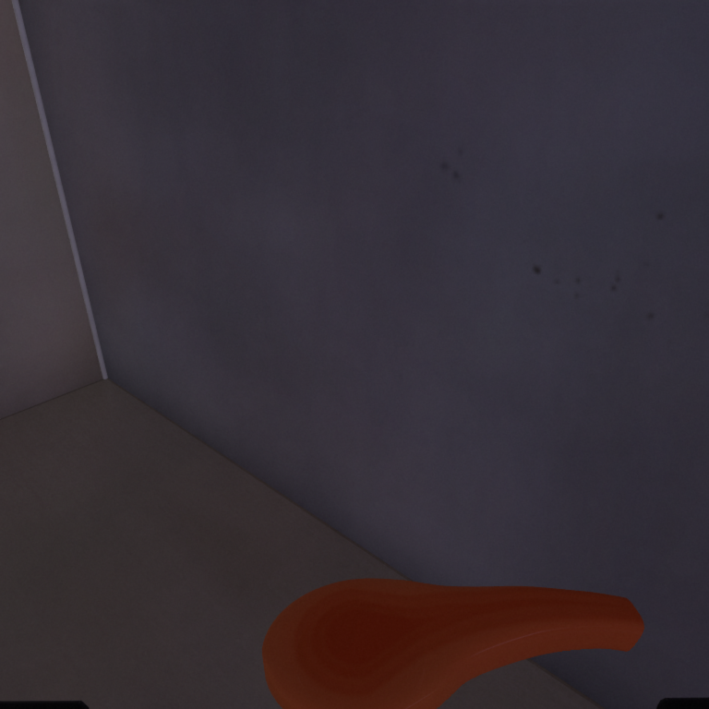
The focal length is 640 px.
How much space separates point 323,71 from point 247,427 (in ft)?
1.08

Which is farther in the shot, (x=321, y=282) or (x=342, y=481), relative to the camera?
(x=342, y=481)

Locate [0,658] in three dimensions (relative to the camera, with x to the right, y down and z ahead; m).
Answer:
(-0.245, 0.210, 0.439)

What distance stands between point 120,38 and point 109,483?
1.295 feet

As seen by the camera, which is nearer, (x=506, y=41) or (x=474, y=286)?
(x=506, y=41)

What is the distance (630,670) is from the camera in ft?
1.21

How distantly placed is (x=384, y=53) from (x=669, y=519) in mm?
282

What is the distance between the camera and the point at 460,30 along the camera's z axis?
305 mm

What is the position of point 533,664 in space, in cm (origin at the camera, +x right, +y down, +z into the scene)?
(11.8, 20.5, 42.1)

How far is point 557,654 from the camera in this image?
0.41m

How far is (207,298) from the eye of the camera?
562 mm

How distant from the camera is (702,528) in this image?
30.6cm

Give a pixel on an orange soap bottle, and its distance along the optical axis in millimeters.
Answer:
(316, 658), 97 millimeters

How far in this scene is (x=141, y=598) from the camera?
482 mm

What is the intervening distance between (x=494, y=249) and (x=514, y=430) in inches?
4.18

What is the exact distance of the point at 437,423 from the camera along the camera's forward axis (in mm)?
411

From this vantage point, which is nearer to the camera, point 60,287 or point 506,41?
point 506,41

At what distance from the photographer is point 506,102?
0.987 feet
